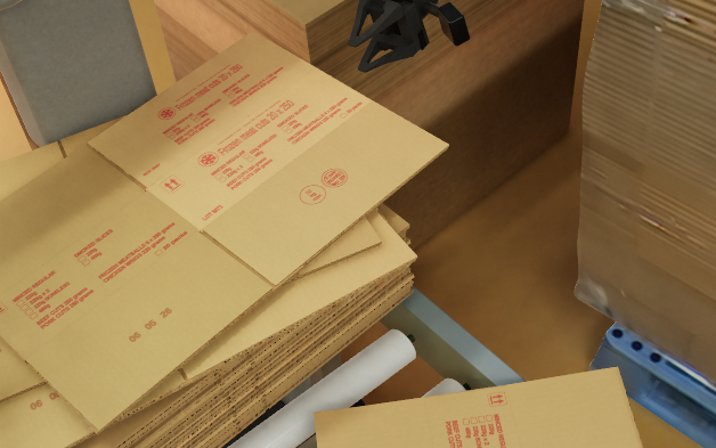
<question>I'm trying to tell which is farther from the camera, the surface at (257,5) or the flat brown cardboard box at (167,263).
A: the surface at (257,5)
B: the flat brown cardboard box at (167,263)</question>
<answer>A</answer>
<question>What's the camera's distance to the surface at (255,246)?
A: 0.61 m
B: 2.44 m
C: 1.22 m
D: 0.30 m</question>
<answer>C</answer>
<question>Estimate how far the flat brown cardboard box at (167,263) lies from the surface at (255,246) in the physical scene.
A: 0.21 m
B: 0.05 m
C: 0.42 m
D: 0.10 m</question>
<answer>D</answer>
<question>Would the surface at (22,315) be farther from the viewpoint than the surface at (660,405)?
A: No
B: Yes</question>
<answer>A</answer>
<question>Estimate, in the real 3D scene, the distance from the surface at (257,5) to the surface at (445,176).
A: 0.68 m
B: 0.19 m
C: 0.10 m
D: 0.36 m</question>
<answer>A</answer>
